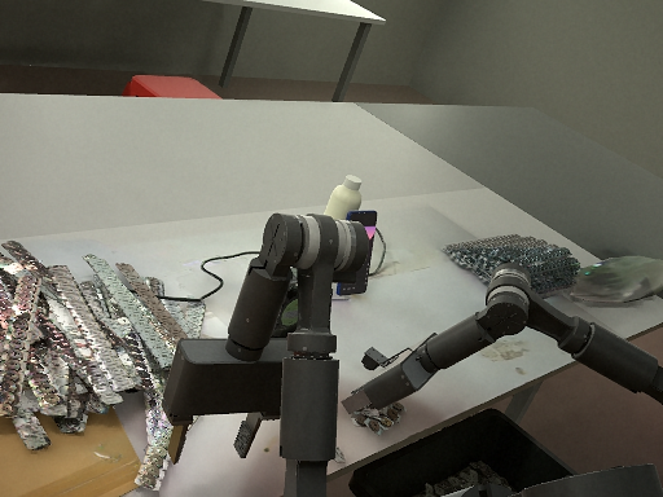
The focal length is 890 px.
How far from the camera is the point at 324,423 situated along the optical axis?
2.963 feet

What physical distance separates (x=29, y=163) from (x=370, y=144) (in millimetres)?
1101

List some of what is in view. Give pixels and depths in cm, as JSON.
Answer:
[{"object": "long perforated strip", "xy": [130, 308], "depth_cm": 129.9}]

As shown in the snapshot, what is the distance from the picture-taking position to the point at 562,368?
1745 millimetres

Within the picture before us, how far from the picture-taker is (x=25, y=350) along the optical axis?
112.5 cm

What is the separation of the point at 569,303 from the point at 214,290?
0.904 meters

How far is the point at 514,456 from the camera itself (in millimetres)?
1794

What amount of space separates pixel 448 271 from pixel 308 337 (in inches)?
42.31

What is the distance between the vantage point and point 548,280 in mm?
2003

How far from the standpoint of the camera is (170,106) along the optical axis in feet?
7.325

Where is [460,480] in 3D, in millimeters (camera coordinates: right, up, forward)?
(251, -453, 1728)

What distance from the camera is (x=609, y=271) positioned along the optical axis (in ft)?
7.342

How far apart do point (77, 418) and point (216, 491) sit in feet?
0.650

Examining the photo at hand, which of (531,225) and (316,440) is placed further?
(531,225)

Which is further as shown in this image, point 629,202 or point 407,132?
point 629,202

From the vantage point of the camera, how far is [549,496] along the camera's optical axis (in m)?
0.587

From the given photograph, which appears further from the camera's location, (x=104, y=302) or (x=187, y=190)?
(x=187, y=190)

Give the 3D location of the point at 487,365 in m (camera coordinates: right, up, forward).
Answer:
(0.288, -0.216, 1.632)
